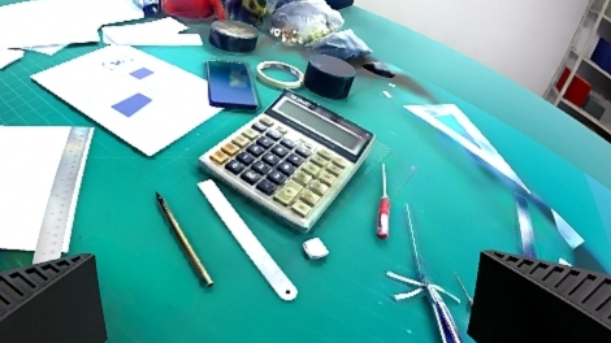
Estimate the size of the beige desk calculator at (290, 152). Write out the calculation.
Actual size ≈ 15.7 cm
Edges: (247, 123), (343, 187)
Size in pixels = sqrt((343 - 247)^2 + (187 - 123)^2) = 115 px
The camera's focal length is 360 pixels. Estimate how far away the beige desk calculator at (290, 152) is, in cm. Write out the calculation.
Distance from the camera = focal length * actual size / size in pixels = 360 * 15.7 / 115 = 49.1 cm
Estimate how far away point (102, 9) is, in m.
0.789
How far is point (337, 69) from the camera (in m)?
0.643
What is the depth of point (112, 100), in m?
0.500
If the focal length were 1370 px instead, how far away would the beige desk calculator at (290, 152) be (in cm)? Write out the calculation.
Distance from the camera = focal length * actual size / size in pixels = 1370 * 15.7 / 115 = 187.0 cm
